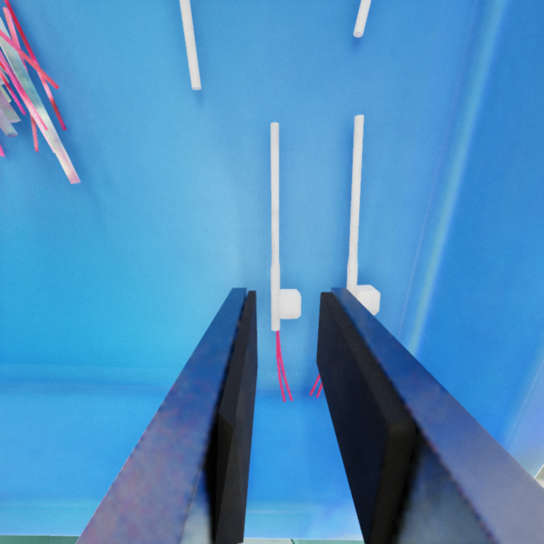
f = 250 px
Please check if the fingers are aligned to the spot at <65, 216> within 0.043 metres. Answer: no
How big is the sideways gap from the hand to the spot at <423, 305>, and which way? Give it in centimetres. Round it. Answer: right 4
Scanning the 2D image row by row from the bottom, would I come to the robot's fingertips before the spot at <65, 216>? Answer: yes
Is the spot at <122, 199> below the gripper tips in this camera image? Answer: no
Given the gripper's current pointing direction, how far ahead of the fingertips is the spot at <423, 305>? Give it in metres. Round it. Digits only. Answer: 0.01
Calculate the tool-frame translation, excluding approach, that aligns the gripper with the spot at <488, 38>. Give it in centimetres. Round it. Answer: right 5, then up 7
